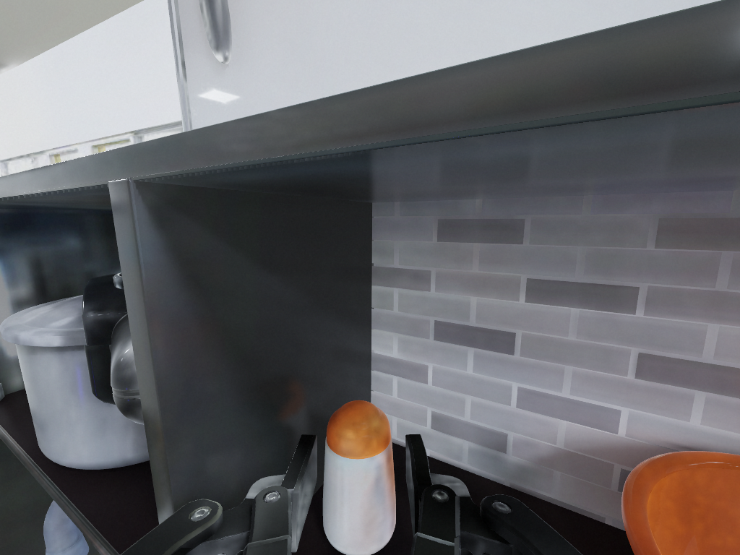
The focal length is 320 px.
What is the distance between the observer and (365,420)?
134 millimetres

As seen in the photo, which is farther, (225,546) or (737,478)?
(737,478)

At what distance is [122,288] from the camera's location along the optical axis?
0.590 feet

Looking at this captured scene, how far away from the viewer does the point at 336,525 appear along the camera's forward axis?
136 mm

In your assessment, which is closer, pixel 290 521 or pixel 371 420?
pixel 290 521

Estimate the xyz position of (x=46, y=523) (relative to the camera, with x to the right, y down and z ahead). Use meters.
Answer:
(-0.225, 0.171, 0.223)

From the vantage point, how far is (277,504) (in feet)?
0.323

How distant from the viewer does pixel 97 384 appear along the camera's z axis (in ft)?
0.545

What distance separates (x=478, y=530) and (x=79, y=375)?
0.647ft

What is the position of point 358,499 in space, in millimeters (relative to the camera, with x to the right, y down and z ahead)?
(-5, 91, 131)

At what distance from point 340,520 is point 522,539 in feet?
0.260

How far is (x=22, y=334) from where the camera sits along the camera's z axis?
0.524ft

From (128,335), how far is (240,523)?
3.37 inches

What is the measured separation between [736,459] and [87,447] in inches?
11.64

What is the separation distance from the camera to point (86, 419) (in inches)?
6.73

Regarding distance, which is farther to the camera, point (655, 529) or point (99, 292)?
point (99, 292)

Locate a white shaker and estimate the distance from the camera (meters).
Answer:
(363, 504), 0.132 meters

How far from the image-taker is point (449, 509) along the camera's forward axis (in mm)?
95
